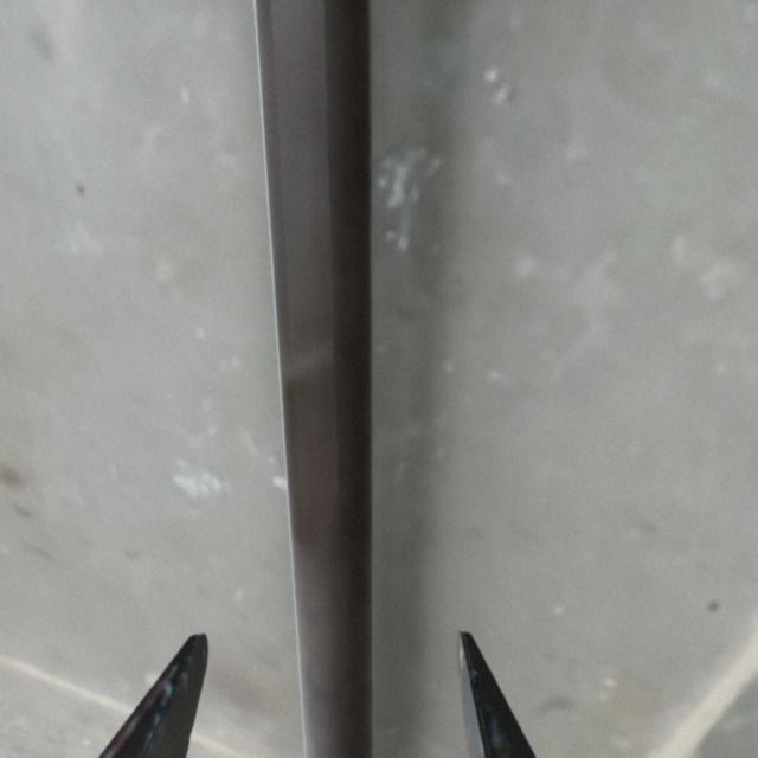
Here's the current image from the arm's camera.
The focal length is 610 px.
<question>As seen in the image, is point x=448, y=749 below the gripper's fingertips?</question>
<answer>Yes.</answer>
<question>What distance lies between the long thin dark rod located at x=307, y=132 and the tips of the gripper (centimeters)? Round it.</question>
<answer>Approx. 9 cm.</answer>
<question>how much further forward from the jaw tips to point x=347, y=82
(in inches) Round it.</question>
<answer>Approx. 1 in.</answer>
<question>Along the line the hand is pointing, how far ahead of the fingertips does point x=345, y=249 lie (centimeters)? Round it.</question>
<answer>Approx. 3 cm.</answer>
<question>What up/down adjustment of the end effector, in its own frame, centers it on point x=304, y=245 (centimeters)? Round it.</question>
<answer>7 cm up.</answer>
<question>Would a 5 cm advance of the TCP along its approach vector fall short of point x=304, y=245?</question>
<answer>No.</answer>
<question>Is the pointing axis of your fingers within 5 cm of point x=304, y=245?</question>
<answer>No.</answer>
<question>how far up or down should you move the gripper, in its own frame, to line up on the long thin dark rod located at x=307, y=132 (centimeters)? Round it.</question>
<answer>8 cm up.</answer>
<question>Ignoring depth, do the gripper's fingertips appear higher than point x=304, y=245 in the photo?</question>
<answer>No.</answer>
